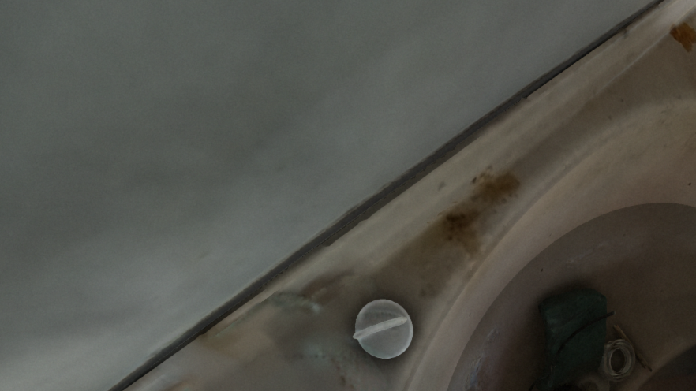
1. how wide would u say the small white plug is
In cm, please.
Roughly 2.5 centimetres.
